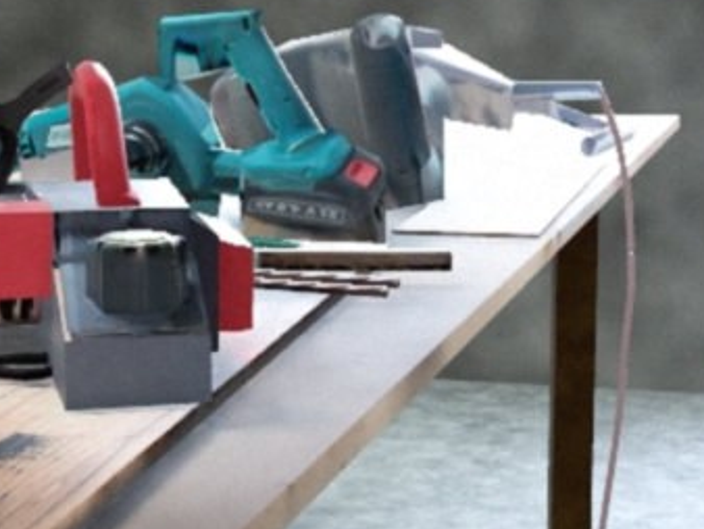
Pixel (x=180, y=413) — depth?
Estimated at 2.7 ft.
pixel (x=244, y=71) further from lens than the white board at (x=544, y=194)
Yes or no?
No
the camera and pixel (x=305, y=178) less than 2.2 ft apart? Yes or no?
No
Which has the larger distance to the camera, pixel (x=584, y=96) or pixel (x=142, y=275)?
Pixel (x=584, y=96) is further away.
Tell me how far into the scene pixel (x=586, y=242) sits, measured from the camera.
Close to 8.3 ft.
What is the distance between the camera and pixel (x=26, y=507)?
I'd say 2.2 ft.
